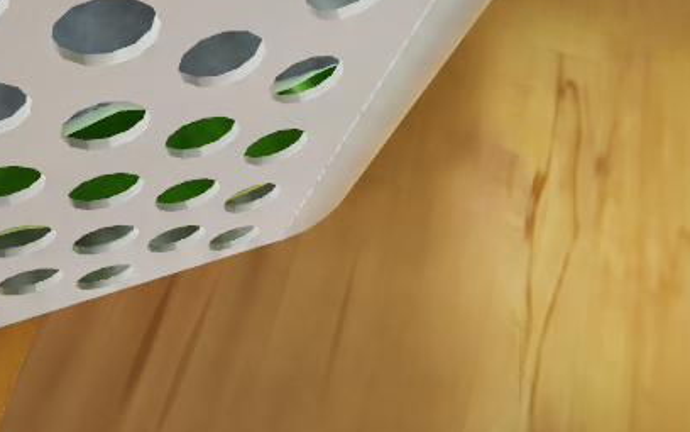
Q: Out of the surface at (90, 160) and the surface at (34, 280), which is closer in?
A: the surface at (90, 160)
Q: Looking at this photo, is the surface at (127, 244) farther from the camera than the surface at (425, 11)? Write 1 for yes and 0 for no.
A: 1
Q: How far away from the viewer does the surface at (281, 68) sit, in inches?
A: Its depth is about 2.8 inches.
